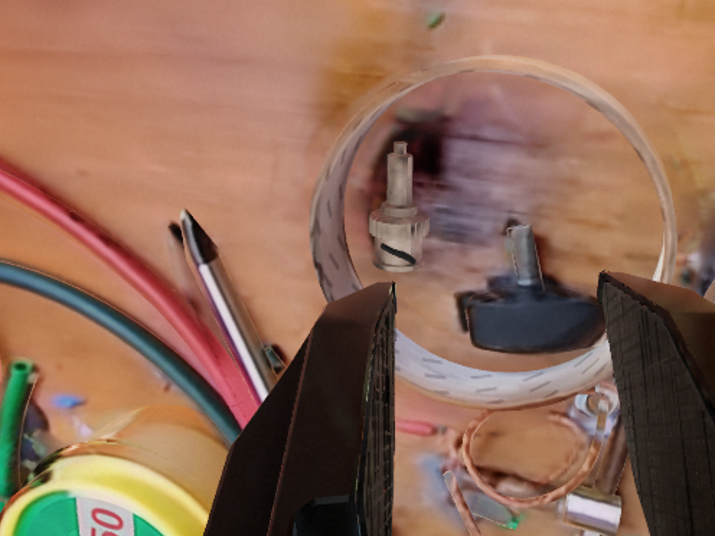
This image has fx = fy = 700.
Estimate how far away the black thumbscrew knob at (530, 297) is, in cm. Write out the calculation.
Physical span ~ 3.2 cm
Edge pixels: (518, 226), (541, 355)
Span in the image = sqrt((541 - 518)**2 + (355 - 226)**2) = 131 px
Distance = focal length * physical span / span in the image = 700 * 3.2 / 131 = 17.1 cm
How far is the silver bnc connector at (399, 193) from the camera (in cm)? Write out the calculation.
Physical span ~ 3.1 cm
Edge pixels: (399, 141), (399, 272)
Span in the image = 272 - 141 = 131 px
Distance = focal length * physical span / span in the image = 700 * 3.1 / 131 = 16.6 cm
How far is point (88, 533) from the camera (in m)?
0.191
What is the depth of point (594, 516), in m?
0.181
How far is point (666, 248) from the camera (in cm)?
14.8
